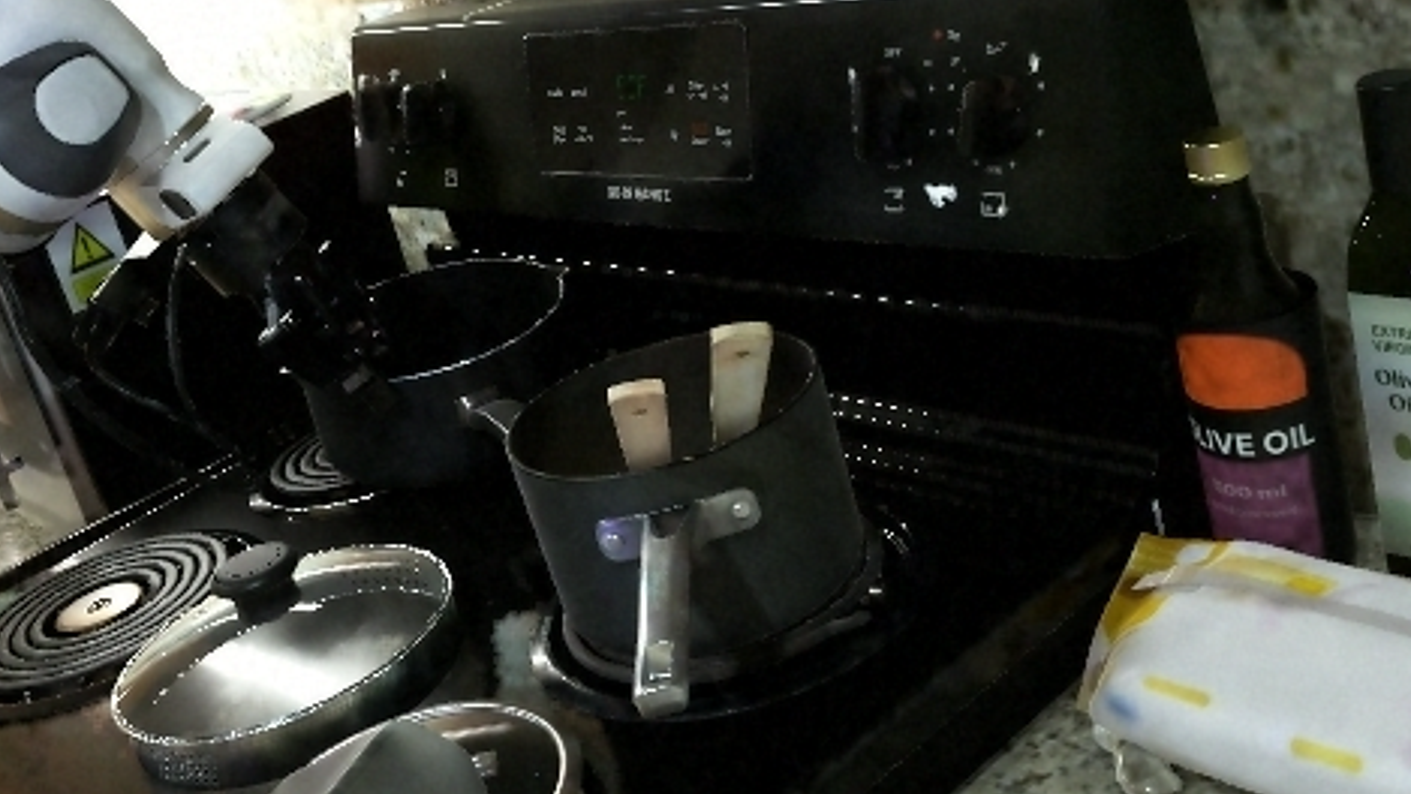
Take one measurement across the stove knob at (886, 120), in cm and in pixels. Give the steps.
True size ≈ 5.6 cm
Edge pixels: (886, 63), (886, 162)
Size in the image = 162 - 63 = 99 px
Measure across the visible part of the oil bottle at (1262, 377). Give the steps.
True size ≈ 7.0 cm
Edge pixels: (1185, 389), (1329, 367)
Size in the image = sqrt((1329 - 1185)^2 + (389 - 367)^2) = 146 px
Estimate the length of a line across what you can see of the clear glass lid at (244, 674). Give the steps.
True size ≈ 20.1 cm
Edge pixels: (126, 736), (446, 568)
Size in the image = sqrt((446 - 126)^2 + (736 - 568)^2) = 361 px
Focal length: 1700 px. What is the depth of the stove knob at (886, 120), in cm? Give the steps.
Distance from the camera = focal length * true size / size in the image = 1700 * 5.6 / 99 = 96.2 cm
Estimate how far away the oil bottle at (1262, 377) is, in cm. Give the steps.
Distance from the camera = focal length * true size / size in the image = 1700 * 7.0 / 146 = 81.5 cm
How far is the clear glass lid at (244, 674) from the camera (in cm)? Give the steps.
Distance from the camera = focal length * true size / size in the image = 1700 * 20.1 / 361 = 94.7 cm
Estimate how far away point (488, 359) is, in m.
1.161
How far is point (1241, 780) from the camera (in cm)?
74.7
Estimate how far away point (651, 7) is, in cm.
112.6
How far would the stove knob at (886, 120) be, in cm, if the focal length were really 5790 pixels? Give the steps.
Distance from the camera = focal length * true size / size in the image = 5790 * 5.6 / 99 = 327.5 cm
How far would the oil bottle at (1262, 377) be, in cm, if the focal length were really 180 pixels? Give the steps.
Distance from the camera = focal length * true size / size in the image = 180 * 7.0 / 146 = 8.6 cm
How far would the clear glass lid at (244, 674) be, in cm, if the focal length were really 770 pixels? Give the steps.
Distance from the camera = focal length * true size / size in the image = 770 * 20.1 / 361 = 42.9 cm
